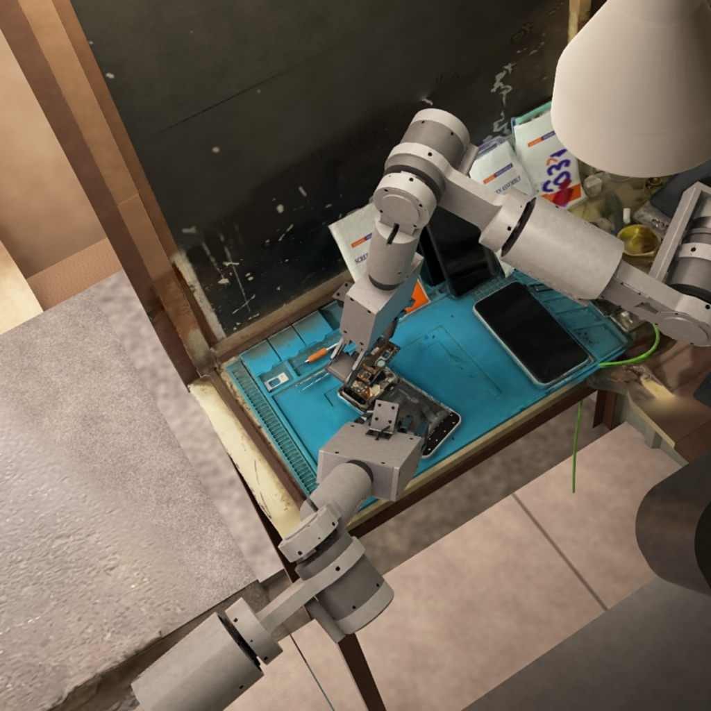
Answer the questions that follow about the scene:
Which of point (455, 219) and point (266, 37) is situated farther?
point (455, 219)

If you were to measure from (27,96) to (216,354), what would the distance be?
1571mm

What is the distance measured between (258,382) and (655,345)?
1.694 feet

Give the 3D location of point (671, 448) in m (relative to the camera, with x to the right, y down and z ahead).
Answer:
(0.684, 0.202, 2.086)

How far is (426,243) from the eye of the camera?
4.282 feet

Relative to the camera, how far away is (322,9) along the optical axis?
1004mm

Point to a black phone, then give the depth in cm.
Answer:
(539, 340), 125.9 cm

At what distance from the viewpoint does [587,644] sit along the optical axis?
18.94 inches

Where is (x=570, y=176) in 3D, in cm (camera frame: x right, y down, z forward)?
(30.3, -25.3, 135.9)

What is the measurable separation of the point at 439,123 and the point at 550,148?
456mm

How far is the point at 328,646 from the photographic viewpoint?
1977 mm

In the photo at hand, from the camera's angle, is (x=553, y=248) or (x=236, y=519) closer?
(x=553, y=248)

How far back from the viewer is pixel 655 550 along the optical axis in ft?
1.16

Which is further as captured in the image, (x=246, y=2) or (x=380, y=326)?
(x=380, y=326)

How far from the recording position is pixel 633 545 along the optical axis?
201.2 centimetres

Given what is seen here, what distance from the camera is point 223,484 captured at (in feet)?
7.33

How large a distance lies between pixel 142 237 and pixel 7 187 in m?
1.79

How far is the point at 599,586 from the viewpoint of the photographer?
197.3 cm
